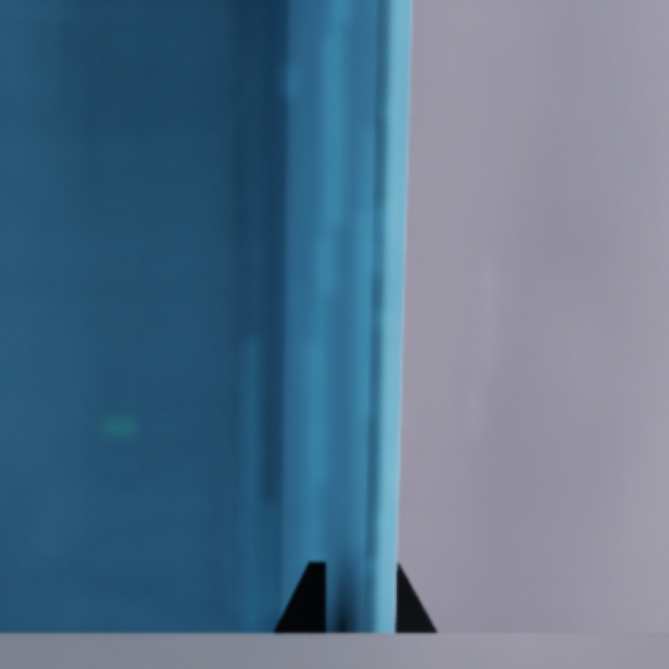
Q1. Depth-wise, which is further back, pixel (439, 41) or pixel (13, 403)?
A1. pixel (439, 41)

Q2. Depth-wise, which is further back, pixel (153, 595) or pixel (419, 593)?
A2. pixel (419, 593)

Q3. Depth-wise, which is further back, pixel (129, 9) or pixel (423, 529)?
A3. pixel (423, 529)

